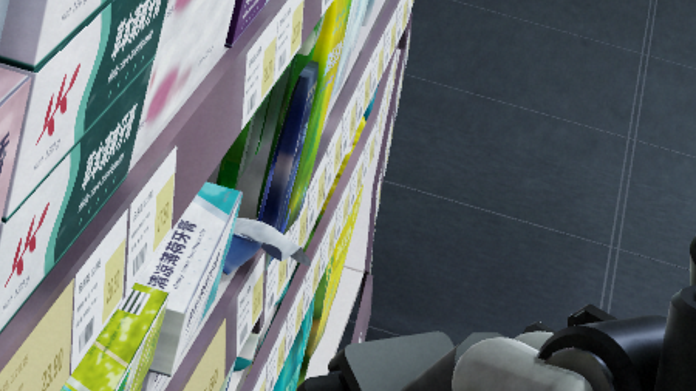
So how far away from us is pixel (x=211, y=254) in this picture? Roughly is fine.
142cm
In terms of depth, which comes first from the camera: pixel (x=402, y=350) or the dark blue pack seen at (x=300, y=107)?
Pixel (x=402, y=350)
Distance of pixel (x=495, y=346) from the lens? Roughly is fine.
97cm
